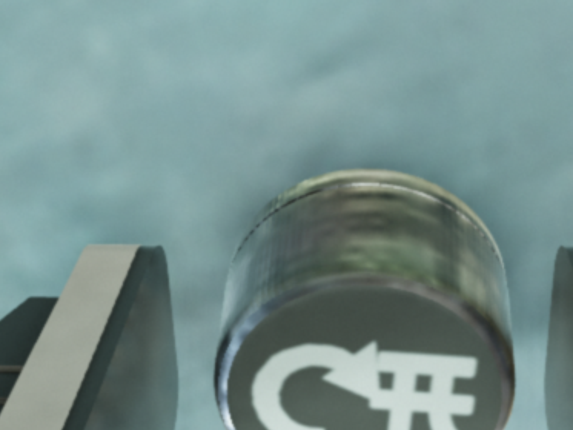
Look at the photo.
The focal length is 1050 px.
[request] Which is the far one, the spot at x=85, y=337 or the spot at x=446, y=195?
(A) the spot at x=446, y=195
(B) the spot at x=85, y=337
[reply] (A)
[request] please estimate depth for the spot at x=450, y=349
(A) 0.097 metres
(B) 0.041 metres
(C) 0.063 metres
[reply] (A)
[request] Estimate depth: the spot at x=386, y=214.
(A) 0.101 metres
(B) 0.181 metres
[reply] (A)
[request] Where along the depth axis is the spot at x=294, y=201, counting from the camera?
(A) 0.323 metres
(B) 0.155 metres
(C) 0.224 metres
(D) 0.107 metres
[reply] (D)
